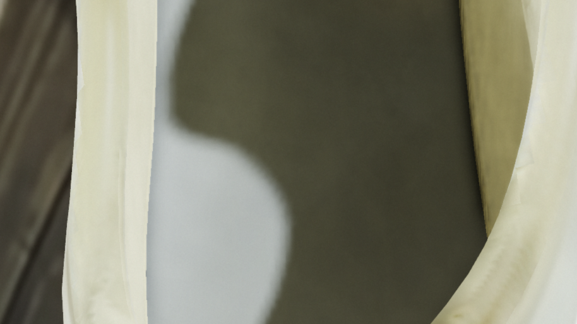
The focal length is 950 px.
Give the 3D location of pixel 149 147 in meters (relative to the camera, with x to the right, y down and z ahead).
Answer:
(-0.029, -0.003, 0.197)

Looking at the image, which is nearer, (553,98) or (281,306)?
(553,98)

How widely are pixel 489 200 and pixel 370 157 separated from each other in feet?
0.087

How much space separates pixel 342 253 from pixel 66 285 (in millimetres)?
79

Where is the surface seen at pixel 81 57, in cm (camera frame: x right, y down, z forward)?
(-3.0, -1.5, 13.8)

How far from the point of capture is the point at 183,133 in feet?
0.669

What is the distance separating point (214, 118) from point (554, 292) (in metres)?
0.098

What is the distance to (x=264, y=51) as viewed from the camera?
21.0cm

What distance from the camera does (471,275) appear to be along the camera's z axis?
11.5cm

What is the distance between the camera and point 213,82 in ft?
0.680

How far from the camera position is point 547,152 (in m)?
0.130

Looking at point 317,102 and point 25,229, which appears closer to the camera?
point 317,102

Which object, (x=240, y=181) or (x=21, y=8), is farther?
(x=21, y=8)

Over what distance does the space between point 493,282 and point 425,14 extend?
4.38 inches

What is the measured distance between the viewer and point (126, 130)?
5.38 inches

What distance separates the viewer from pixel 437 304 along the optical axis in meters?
0.195

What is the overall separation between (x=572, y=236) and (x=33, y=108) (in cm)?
15.0

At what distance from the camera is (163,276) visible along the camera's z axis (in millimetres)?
196

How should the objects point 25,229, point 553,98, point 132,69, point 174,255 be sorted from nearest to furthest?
1. point 553,98
2. point 132,69
3. point 174,255
4. point 25,229

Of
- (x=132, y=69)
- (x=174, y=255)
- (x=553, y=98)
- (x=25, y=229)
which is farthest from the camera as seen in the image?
(x=25, y=229)

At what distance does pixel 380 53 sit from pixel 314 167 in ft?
0.099

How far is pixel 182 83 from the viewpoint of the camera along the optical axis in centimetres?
20.7

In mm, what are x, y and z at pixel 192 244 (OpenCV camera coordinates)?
(-20, 17, 197)
